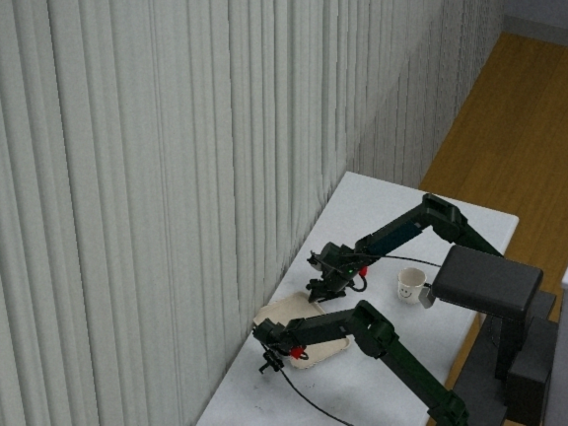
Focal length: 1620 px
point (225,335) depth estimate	4.29 m
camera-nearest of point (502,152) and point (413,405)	point (413,405)
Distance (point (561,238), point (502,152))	0.51 m
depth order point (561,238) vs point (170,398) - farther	point (561,238)
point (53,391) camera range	3.31 m
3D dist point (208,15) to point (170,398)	0.99 m
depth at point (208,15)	3.58 m
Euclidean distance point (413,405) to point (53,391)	1.26 m
